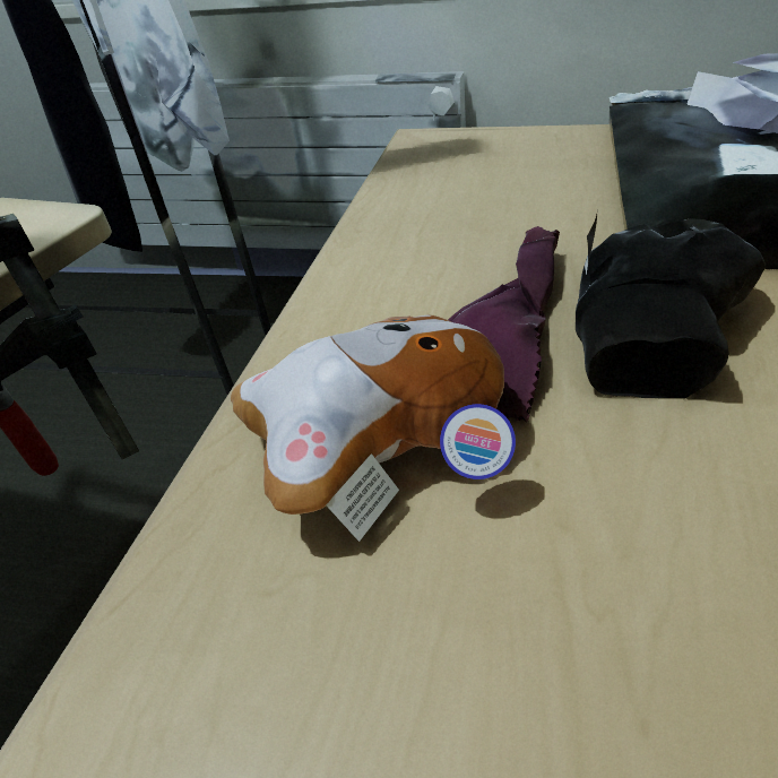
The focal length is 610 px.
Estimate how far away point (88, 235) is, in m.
0.57
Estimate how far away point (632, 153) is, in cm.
55.3
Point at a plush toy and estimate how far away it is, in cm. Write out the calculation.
Position in the image: (370, 381)
Edge pixels: (263, 476), (500, 360)
Size in pixels = √((500 − 263)² + (476 − 360)²) = 264 px
Physical size ≈ 12.0 cm
Depth = focal length × physical size / size in pixels = 610 × 12.0 / 264 = 27.7 cm
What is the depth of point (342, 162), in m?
1.71
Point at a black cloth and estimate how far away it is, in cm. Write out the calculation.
Position in the image: (634, 281)
Edge pixels: (578, 300), (725, 313)
Size in pixels = √((725 − 578)² + (313 − 300)²) = 148 px
Physical size ≈ 8.0 cm
Depth = focal length × physical size / size in pixels = 610 × 8.0 / 148 = 33.0 cm
